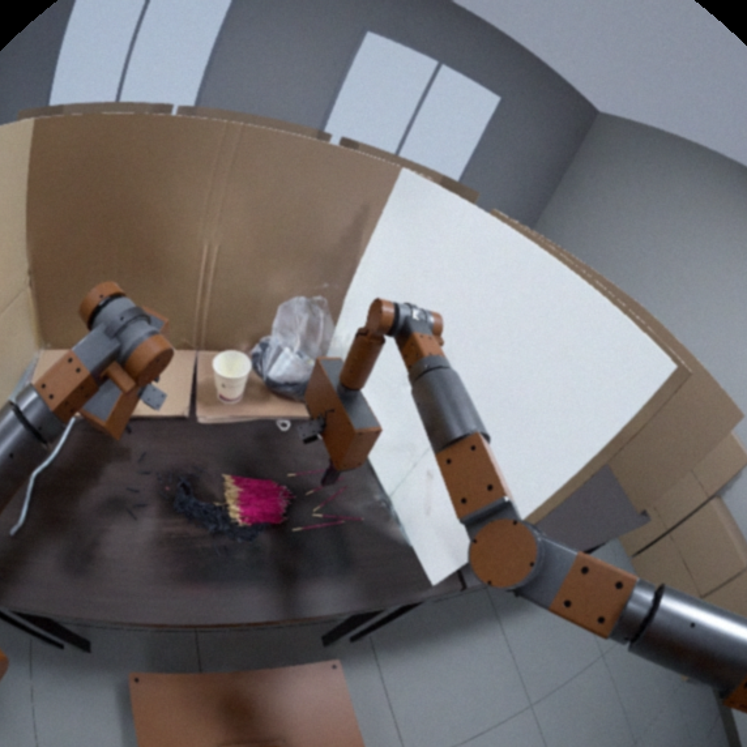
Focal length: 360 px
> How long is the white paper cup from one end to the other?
105 millimetres
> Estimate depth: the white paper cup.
643 millimetres
